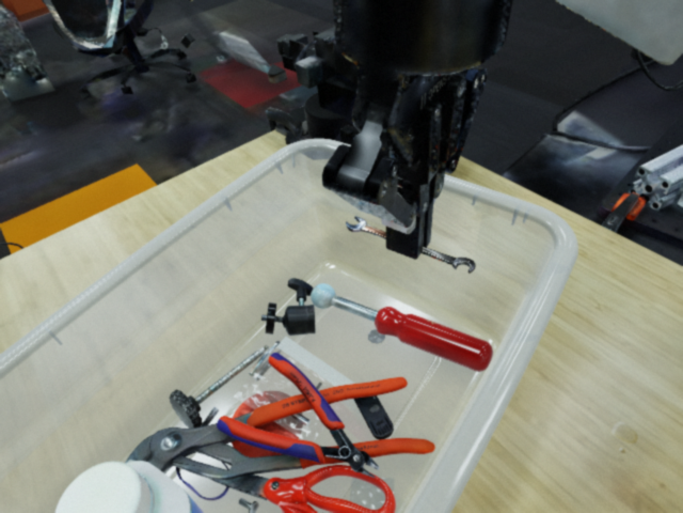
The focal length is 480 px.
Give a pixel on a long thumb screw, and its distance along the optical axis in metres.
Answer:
[188, 412], 0.391 metres

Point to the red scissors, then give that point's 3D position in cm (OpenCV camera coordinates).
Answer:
(295, 496), at (-3.4, 17.6, 35.5)

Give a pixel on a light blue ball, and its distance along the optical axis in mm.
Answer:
(327, 292), 479 mm

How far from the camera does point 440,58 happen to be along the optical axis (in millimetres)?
182

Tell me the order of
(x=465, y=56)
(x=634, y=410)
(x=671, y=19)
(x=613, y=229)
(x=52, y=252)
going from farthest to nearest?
1. (x=52, y=252)
2. (x=613, y=229)
3. (x=634, y=410)
4. (x=465, y=56)
5. (x=671, y=19)

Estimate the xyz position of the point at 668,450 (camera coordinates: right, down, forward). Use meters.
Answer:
(0.248, 0.147, 0.365)

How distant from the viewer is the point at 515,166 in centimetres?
71.5

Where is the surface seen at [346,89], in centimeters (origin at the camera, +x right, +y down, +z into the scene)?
(0.6, -22.2, 64.1)

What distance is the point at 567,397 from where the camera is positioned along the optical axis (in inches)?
15.89

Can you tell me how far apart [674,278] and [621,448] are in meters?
0.203

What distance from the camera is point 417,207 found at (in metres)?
0.257

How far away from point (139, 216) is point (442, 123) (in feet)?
1.681

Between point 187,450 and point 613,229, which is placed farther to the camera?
point 613,229

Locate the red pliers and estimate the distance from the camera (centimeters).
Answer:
(264, 438), 36.7 centimeters

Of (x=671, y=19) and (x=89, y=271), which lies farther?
(x=89, y=271)

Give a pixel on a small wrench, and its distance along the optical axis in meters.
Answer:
(457, 261), 0.288 meters

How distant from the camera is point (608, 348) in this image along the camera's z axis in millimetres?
432

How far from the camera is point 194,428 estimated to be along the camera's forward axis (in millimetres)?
389

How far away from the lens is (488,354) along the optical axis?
0.408 metres

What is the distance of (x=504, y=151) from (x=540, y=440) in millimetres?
1826

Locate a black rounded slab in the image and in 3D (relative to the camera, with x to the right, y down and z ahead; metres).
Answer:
[374, 417], at (0.027, 0.133, 0.399)

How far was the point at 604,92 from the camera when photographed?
2.734 feet

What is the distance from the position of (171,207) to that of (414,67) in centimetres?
52.9
